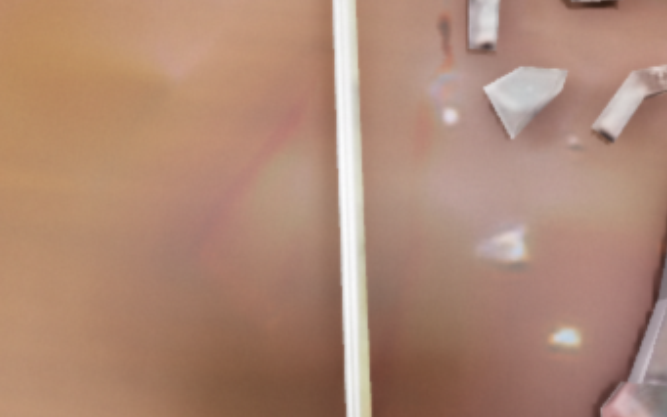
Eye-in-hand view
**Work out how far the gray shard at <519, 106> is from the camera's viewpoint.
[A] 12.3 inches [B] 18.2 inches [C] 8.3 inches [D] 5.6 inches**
[C] 8.3 inches

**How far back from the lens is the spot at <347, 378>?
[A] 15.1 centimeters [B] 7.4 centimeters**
[A] 15.1 centimeters

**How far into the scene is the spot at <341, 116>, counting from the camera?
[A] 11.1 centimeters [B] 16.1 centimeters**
[B] 16.1 centimeters

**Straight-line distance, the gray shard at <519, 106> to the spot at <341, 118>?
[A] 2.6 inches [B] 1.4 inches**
[A] 2.6 inches

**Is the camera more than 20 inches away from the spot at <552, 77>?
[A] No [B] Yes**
[A] No

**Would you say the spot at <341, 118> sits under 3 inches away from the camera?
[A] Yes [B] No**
[B] No

